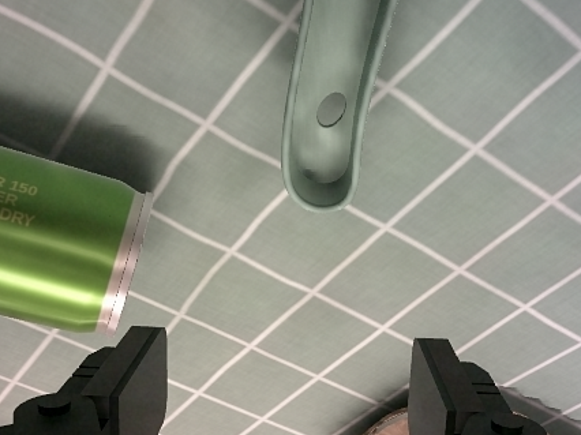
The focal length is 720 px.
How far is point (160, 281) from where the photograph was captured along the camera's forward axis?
0.299m

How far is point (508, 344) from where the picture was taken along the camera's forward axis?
1.051ft

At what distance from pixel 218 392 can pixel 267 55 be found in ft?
0.627

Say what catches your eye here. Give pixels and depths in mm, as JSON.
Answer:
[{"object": "green drink can", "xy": [36, 213], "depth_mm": 221}, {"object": "light green dustpan", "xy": [351, 59], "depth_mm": 193}]

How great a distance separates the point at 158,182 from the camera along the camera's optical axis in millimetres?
263

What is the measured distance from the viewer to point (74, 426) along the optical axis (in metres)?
0.106

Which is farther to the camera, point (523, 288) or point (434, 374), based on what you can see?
point (523, 288)

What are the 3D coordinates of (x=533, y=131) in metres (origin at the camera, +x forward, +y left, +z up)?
(0.241, -0.082, 0.029)

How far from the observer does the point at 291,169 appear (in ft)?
0.671

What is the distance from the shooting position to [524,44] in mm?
219

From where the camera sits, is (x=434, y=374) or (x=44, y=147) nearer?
(x=434, y=374)

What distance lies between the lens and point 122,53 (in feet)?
0.747

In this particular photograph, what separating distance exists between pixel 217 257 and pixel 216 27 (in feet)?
0.329

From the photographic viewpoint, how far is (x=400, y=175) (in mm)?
256

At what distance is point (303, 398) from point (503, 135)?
17.6 centimetres

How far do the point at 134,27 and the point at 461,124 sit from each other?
0.110m

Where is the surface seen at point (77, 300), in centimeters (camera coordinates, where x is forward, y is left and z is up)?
(22.6, 6.7, -2.6)

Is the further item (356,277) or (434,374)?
(356,277)
